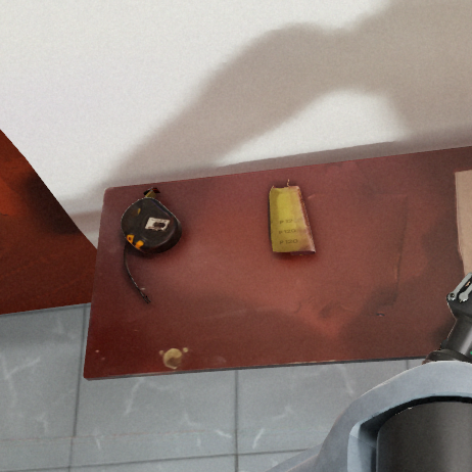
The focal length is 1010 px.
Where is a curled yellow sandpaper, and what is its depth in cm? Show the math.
Position in the image: (283, 214)
Edge pixels: (283, 188), (294, 255)
Size in the image = sqrt((294 - 283)^2 + (255 - 188)^2) = 68 px
True size ≈ 9.8 cm
Distance = focal length * true size / size in the image = 1010 * 9.8 / 68 = 145.6 cm
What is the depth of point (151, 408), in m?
2.08
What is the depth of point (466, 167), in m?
1.36
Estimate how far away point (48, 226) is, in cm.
187.2
